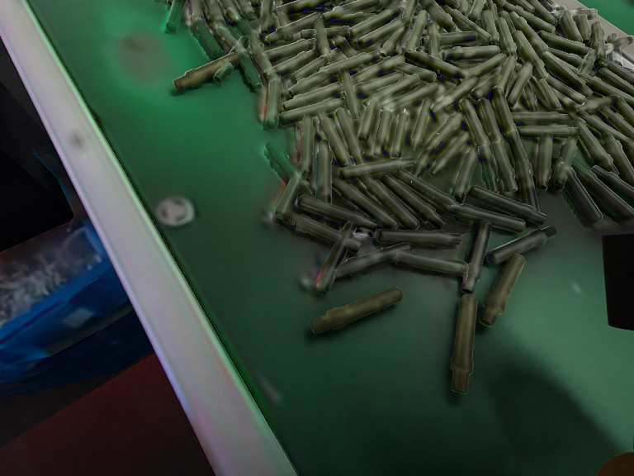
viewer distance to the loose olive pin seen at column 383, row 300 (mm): 118
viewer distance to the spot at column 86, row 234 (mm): 645
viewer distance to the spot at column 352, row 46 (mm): 179
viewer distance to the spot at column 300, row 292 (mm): 124
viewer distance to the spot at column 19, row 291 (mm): 590
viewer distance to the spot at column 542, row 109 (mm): 169
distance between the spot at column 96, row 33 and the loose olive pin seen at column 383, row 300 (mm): 190
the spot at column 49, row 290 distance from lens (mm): 595
